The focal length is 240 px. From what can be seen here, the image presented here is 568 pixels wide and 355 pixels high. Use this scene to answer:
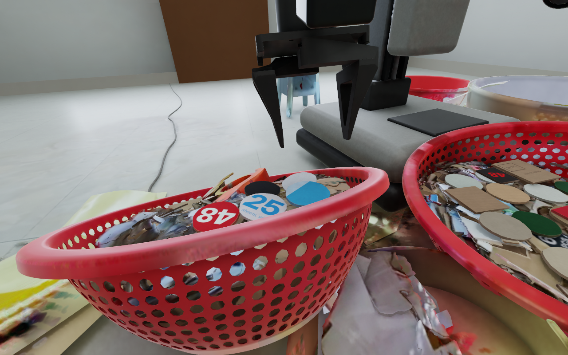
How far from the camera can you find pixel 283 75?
256mm

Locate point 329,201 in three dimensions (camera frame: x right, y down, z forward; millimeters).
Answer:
(36, 19, 188)

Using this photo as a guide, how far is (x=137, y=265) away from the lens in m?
0.146

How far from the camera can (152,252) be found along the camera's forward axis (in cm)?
14.6

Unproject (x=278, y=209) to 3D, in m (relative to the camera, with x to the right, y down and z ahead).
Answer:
(-0.006, 0.039, 0.292)

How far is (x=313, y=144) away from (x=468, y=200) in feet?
1.578

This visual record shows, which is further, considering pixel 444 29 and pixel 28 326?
pixel 444 29

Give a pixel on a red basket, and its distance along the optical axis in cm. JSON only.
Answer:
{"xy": [87, 262], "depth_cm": 15.0}

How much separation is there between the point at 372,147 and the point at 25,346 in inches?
26.96

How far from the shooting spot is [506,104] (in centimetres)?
73.0

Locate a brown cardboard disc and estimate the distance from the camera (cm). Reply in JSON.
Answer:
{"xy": [521, 197], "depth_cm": 39.4}

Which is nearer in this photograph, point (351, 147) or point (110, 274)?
point (110, 274)

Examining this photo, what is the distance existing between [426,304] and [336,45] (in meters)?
0.327

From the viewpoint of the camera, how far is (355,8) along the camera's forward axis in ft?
0.457

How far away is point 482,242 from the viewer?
1.034ft

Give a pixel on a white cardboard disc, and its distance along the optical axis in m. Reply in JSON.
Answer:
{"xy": [549, 191], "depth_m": 0.413}

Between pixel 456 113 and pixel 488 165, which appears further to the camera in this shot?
pixel 456 113

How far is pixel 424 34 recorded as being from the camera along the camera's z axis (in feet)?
1.835

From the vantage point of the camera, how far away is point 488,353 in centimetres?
27.7

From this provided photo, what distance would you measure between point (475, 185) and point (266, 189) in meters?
0.378
